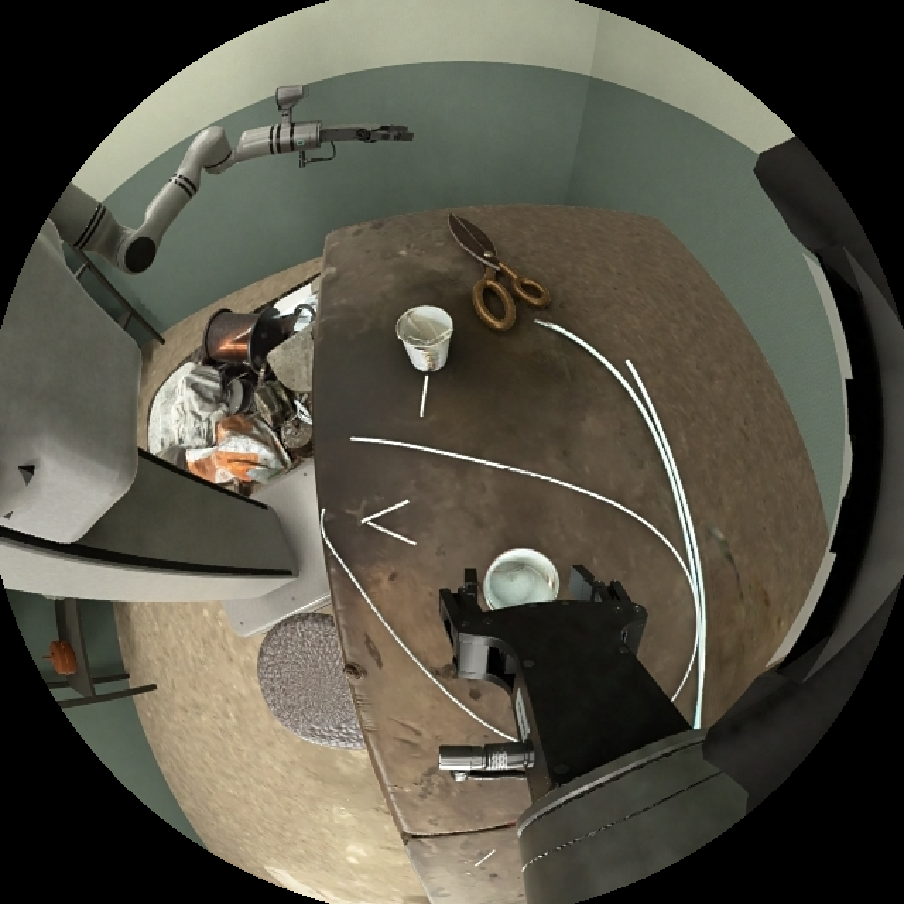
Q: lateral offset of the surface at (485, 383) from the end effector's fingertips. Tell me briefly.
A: 15 mm to the left or so.
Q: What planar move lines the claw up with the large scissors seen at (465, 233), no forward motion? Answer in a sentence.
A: You'd go 29 mm to the left and 384 mm up.
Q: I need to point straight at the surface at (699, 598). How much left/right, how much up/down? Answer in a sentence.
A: Move 200 mm to the right and 66 mm down.
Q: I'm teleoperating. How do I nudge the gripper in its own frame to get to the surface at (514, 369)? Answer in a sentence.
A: Using the gripper's own axes, the move from the fingertips to the surface at (514, 369) is 17 mm to the right, 159 mm up and 139 mm forward.
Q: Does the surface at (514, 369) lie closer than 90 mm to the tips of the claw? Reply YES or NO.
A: NO.
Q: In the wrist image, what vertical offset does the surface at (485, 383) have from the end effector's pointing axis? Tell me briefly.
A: Estimate: 143 mm up.
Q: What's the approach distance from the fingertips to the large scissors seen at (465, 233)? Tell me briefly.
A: Approx. 218 mm.
